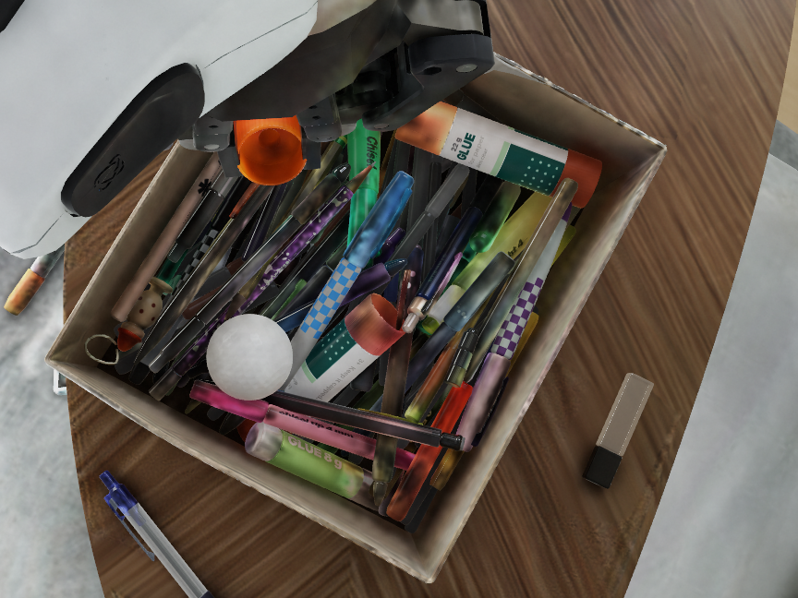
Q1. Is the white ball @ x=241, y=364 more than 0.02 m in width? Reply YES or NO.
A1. YES

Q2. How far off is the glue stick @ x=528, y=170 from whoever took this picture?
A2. Roughly 0.489 m from the viewpoint.

